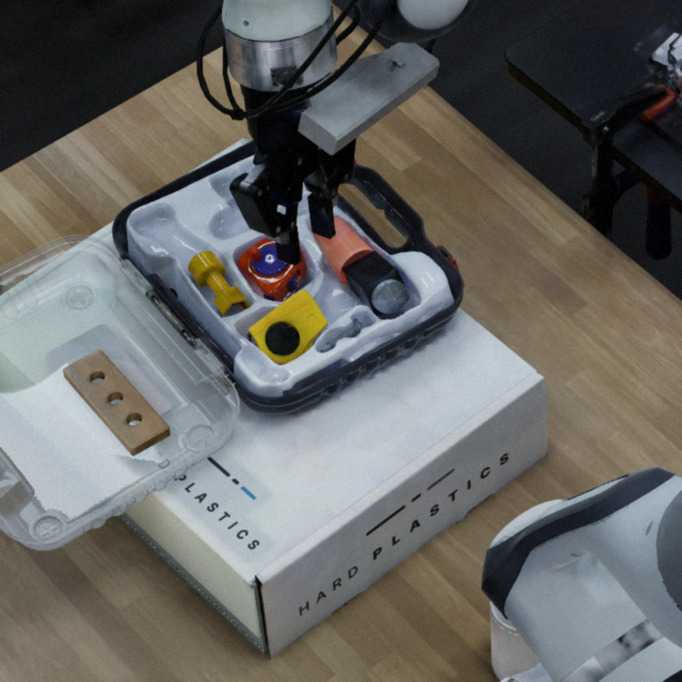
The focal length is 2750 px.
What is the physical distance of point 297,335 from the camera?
2.409 metres

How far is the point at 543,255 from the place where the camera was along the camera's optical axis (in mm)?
2673

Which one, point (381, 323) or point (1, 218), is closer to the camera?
point (381, 323)

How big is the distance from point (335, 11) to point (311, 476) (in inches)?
28.56

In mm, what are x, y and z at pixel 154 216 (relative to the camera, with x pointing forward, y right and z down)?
(2542, -172, -115)

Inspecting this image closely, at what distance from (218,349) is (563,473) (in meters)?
0.336

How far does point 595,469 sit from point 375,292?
267 mm

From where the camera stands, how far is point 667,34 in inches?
108.49

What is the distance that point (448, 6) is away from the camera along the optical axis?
6.863 feet

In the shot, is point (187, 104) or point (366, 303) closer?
point (366, 303)

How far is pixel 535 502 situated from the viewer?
2.476m

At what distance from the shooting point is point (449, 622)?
7.861 ft

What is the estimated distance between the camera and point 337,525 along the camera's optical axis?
2333mm

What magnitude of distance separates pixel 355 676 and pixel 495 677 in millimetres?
121

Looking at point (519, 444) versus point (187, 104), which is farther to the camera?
point (187, 104)

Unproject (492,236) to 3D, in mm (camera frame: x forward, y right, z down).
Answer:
(2695, 149, -102)

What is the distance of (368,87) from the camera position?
217.9 centimetres
